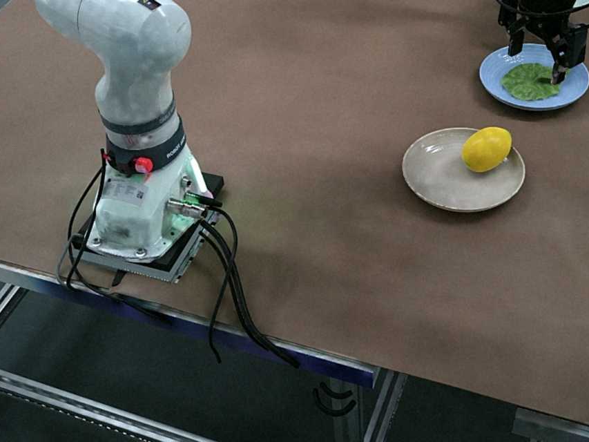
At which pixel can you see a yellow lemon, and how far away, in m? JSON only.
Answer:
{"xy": [482, 154], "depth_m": 1.272}

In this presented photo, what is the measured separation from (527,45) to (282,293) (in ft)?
2.41

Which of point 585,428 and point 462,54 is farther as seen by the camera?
point 462,54

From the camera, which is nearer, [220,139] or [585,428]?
[585,428]

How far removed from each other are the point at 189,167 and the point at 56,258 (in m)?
0.26

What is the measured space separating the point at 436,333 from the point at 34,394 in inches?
40.90

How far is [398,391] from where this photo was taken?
168.9 cm

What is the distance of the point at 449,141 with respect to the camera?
136.3 cm

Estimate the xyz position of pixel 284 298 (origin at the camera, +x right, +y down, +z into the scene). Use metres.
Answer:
(-0.014, 0.114, 1.171)

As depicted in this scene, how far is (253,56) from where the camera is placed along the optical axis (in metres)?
1.61

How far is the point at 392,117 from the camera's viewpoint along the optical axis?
1441mm

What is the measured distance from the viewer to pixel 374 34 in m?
1.63

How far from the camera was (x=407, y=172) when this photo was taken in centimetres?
130.9

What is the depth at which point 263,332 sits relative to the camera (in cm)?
113.1

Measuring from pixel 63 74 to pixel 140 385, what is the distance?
79.3cm

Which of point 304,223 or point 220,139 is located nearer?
point 304,223

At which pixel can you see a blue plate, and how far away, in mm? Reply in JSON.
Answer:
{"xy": [536, 52], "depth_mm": 1516}

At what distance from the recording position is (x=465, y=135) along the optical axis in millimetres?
1362

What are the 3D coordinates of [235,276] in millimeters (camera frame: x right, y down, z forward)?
(-87, 81, 1157)

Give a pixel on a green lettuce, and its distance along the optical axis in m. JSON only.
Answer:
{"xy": [530, 77], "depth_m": 1.477}
